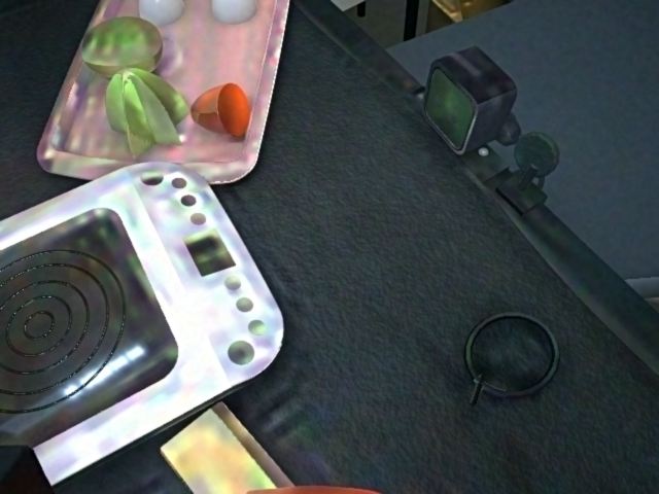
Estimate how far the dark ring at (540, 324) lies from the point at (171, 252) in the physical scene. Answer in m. 0.206
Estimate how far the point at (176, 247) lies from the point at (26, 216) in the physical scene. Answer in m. 0.092
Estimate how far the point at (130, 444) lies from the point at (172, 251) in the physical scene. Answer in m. 0.101
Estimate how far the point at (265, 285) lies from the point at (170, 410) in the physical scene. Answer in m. 0.081
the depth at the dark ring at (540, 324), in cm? 30.7
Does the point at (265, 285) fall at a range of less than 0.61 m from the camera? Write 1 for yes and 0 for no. 1
